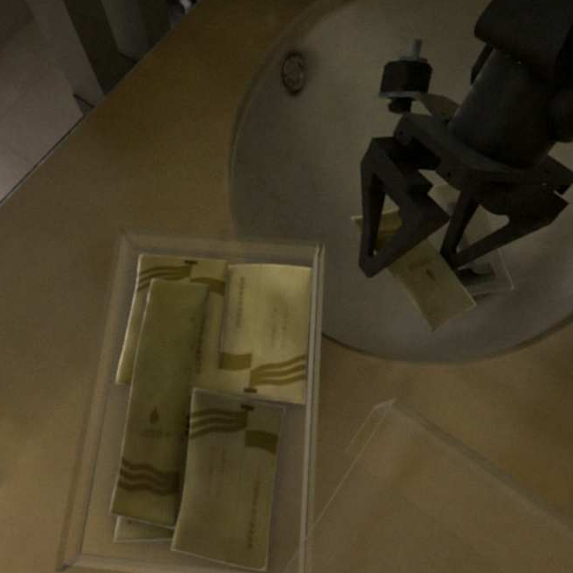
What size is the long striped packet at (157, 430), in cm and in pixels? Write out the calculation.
True size ~ 16.4 cm
Opposite edges: (142, 521), (183, 281)
Size in the image = sqrt((183 - 142)**2 + (521 - 281)**2) = 243 px
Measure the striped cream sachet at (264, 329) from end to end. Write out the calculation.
True size ~ 10.2 cm
Opposite edges: (260, 398), (269, 264)
Size in the image = sqrt((269 - 260)**2 + (398 - 264)**2) = 134 px
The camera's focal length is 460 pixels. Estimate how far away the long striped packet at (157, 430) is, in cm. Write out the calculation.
Distance from the camera = focal length * true size / size in the image = 460 * 16.4 / 243 = 31.0 cm
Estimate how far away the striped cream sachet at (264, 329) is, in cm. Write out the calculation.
Distance from the camera = focal length * true size / size in the image = 460 * 10.2 / 134 = 35.0 cm
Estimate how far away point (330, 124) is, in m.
0.52
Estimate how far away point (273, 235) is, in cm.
47.6
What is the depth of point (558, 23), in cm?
20.7
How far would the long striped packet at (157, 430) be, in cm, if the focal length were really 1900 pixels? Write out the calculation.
Distance from the camera = focal length * true size / size in the image = 1900 * 16.4 / 243 = 128.2 cm
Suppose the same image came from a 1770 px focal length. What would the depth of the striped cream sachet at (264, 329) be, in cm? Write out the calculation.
Distance from the camera = focal length * true size / size in the image = 1770 * 10.2 / 134 = 134.7 cm
